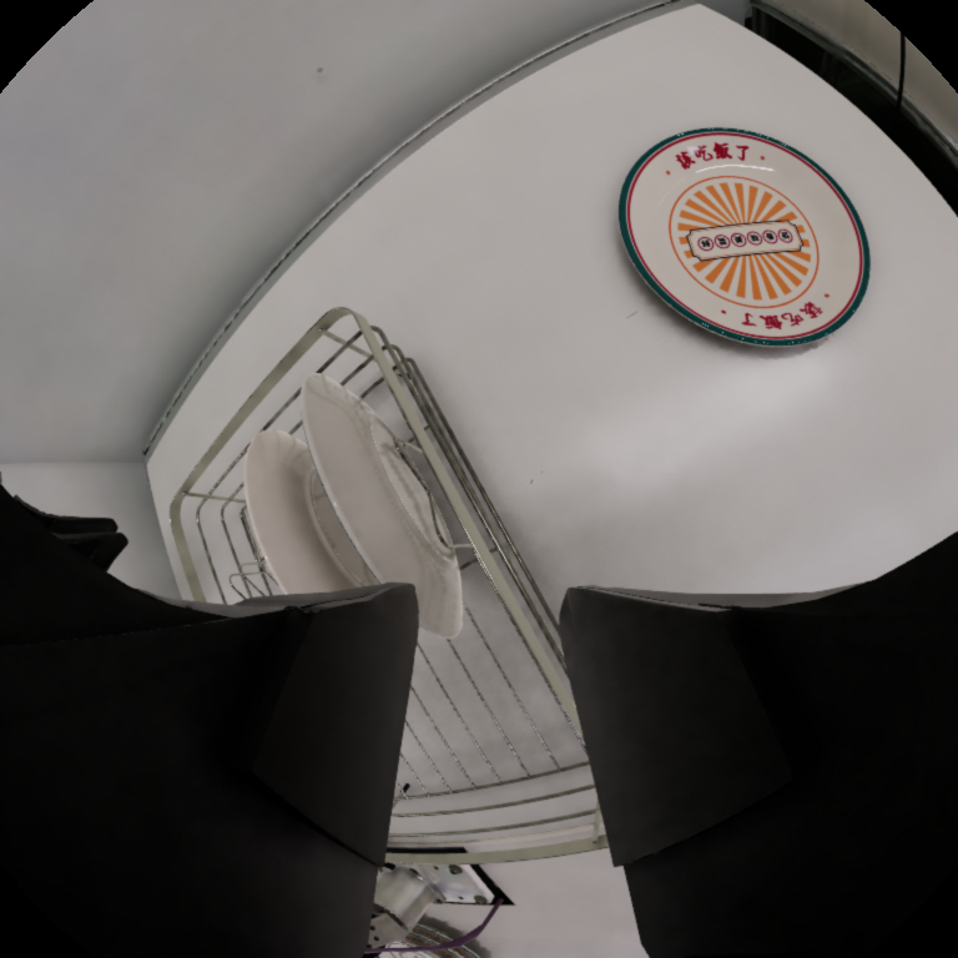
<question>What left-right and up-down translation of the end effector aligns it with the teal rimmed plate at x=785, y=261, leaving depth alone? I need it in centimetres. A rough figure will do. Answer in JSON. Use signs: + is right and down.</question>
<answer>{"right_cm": 23, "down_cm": -9}</answer>
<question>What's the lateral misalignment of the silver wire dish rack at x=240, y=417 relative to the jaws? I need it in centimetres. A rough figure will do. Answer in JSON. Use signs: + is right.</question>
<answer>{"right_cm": -20}</answer>
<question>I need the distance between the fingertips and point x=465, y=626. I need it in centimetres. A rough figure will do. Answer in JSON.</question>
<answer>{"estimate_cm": 28}</answer>
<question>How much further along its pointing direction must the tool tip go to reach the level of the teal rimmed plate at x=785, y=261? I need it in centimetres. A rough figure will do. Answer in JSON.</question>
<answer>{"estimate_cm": 22}</answer>
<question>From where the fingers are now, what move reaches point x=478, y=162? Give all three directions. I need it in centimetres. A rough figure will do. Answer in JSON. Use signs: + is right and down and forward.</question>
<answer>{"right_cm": 0, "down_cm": -17, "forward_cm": 39}</answer>
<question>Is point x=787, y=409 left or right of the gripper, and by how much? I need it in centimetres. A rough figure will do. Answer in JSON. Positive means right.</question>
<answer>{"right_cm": 22}</answer>
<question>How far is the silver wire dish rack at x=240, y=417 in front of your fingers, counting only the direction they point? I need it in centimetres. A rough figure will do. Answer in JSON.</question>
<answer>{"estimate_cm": 23}</answer>
